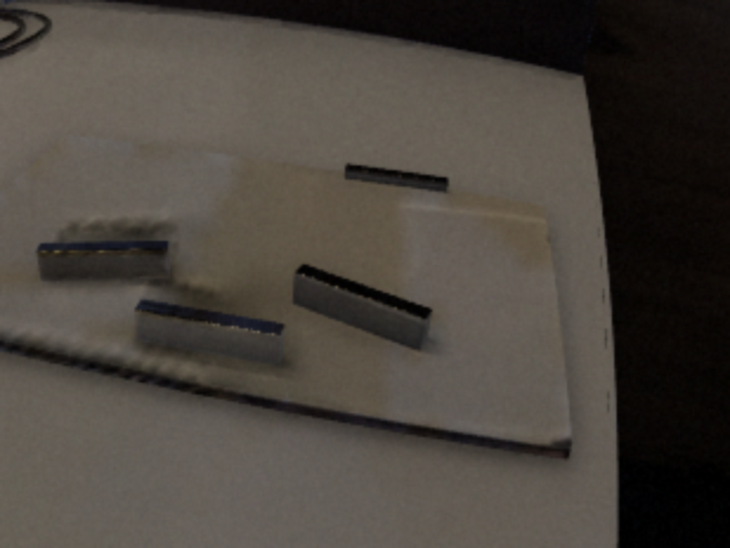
Is it the case that the grey rectangular block at (x=393, y=312) is closer to the camera than the point at (x=303, y=520)? Return a boolean.
Answer:
false
Is the point at (x=464, y=225) in front of the point at (x=232, y=532), as seen from the camera? Return a boolean.
Answer:
false
Is the separation between the point at (x=445, y=485) and the camera under 12cm? Return a boolean.
Answer:
false
Depth to the point at (x=405, y=124), please. Measure in cm. Tell me briefly.
Answer:
Maybe 51.7cm.
Give me the direct distance from the grey rectangular block at (x=393, y=312) to the point at (x=464, y=225). Measure in cm. Tell me briefly.
Answer:
Approximately 11.1cm.
